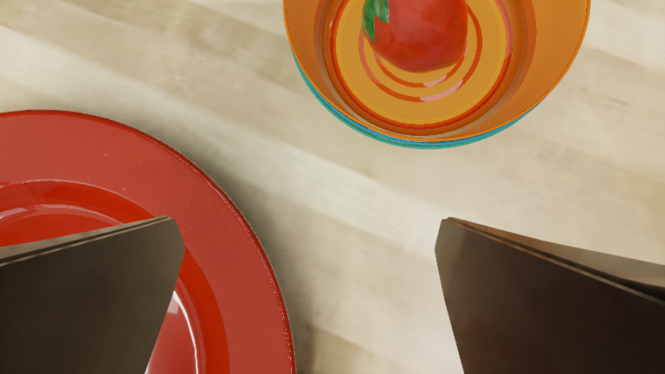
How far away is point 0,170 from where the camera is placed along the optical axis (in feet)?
0.758

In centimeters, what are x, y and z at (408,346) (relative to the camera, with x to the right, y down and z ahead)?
(3.7, 7.8, 22.5)

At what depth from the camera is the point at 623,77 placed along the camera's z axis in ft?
0.760

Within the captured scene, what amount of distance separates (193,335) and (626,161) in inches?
9.08

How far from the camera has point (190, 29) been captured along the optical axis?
25.1cm

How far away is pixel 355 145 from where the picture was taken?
23.8 centimetres

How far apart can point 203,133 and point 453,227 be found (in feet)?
0.590

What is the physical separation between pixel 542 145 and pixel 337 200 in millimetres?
106

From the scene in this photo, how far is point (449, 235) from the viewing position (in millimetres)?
98

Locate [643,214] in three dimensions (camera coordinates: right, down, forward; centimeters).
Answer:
(15.1, 1.3, 22.4)

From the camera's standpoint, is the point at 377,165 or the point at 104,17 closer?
the point at 377,165

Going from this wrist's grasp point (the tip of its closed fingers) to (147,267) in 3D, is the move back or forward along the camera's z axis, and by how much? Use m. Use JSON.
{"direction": "back", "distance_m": 0.019}

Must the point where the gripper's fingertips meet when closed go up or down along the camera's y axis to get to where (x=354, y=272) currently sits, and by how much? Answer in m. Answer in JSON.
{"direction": "down", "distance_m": 0.032}

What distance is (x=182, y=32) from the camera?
252mm

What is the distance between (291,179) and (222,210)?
0.136 feet

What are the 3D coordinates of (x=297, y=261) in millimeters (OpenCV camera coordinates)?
(-18, 38, 233)

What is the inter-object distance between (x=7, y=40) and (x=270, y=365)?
9.08 inches

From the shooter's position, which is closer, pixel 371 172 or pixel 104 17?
pixel 371 172

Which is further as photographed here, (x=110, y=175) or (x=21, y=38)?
(x=21, y=38)

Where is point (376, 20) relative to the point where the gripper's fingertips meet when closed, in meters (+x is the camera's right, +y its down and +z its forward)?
(0.024, -0.079, 0.082)

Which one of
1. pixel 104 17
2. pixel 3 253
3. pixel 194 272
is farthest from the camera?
pixel 104 17

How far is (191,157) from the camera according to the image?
0.799ft

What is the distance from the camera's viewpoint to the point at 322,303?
9.06 inches

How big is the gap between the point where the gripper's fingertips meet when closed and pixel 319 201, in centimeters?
12.7

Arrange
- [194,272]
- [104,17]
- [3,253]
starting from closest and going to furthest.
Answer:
[3,253], [194,272], [104,17]

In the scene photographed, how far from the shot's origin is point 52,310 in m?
0.061
